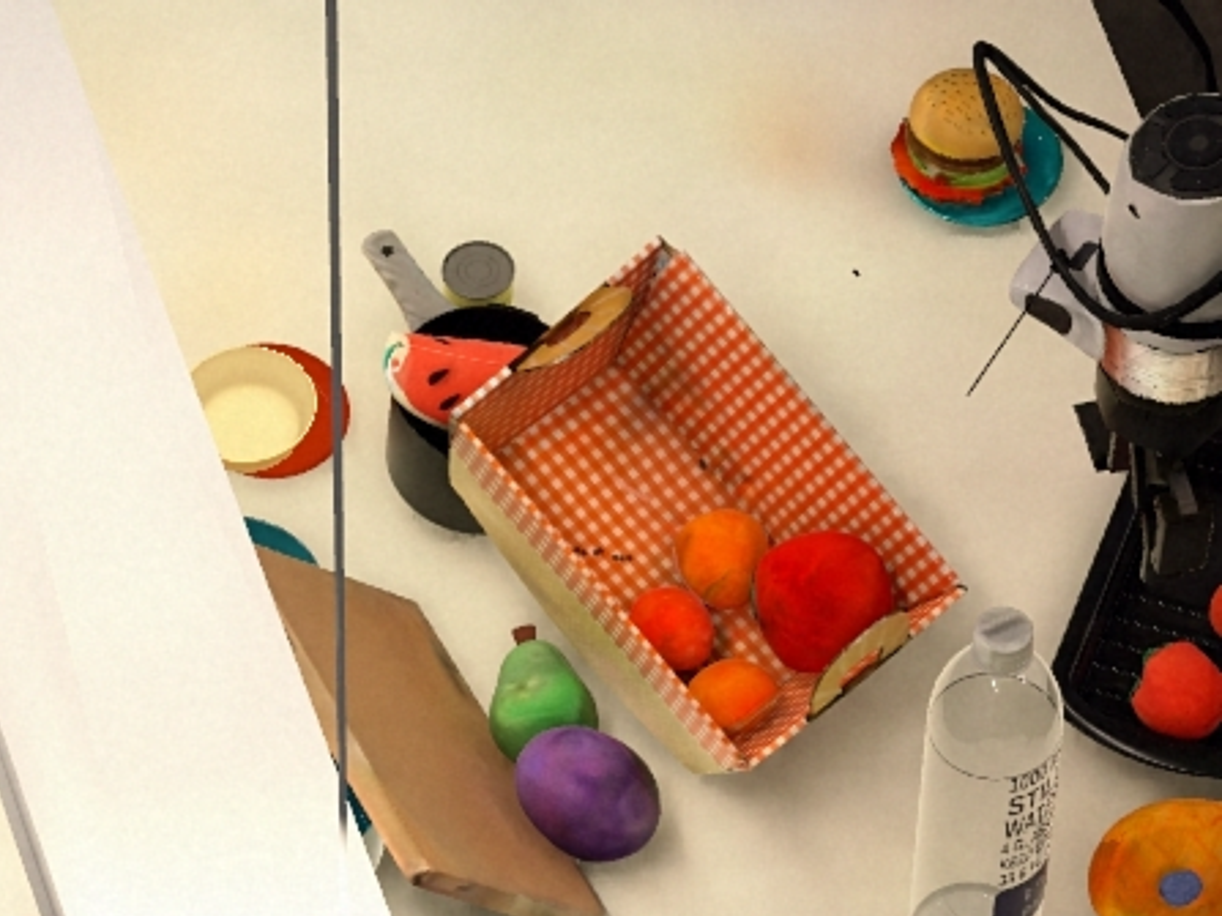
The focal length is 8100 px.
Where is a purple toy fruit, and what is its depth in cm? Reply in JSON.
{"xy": [613, 802], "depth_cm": 449.1}
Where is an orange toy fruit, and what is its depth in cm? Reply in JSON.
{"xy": [720, 575], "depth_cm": 456.9}
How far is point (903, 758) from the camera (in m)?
4.582
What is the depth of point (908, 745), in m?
4.588
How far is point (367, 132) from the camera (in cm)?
487.4
